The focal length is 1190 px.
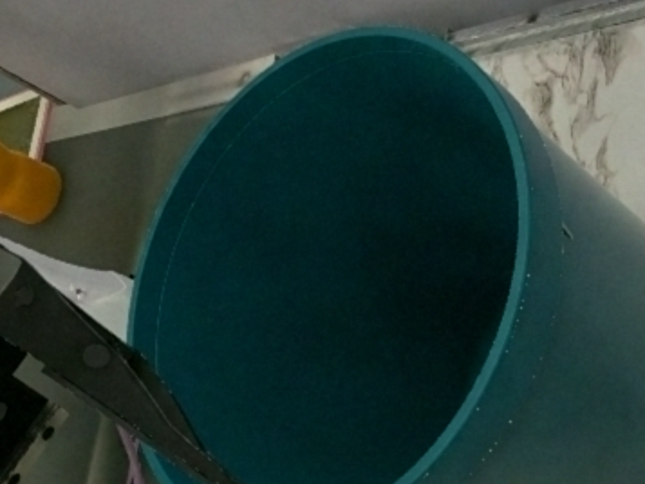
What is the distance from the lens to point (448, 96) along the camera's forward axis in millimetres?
605

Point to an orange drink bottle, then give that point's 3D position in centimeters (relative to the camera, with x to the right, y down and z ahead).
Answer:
[6, 181], at (-31.2, -6.0, 116.9)

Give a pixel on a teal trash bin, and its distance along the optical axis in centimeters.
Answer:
(514, 349), 46.4 centimeters

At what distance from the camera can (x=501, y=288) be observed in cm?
78.4

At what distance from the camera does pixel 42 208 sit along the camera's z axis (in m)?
1.208

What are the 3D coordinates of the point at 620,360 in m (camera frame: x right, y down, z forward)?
(0.131, 0.051, 0.534)

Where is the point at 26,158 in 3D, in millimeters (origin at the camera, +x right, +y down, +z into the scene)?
(-299, -85, 1196)

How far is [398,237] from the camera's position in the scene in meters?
0.722

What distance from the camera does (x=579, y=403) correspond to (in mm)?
516

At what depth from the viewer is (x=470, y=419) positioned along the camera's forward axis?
46.1 cm

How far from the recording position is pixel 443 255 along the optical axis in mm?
746

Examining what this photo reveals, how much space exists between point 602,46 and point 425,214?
0.206 metres

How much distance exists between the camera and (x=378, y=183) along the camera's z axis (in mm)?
687

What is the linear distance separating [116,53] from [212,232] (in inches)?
20.09
